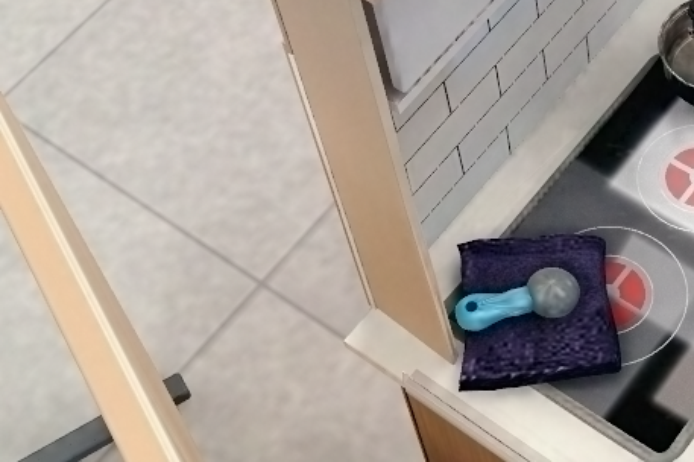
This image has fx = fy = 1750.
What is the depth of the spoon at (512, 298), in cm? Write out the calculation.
Physical size ≈ 8.4 cm
Opposite edges: (455, 308), (579, 288)
Apparent size = √((579 - 455)² + (308 - 288)²) = 126 px
Distance from the camera = focal length × physical size / apparent size = 1750 × 8.4 / 126 = 116.7 cm
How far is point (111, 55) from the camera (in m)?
2.23
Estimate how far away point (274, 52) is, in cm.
221.9
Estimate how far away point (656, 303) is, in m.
1.19
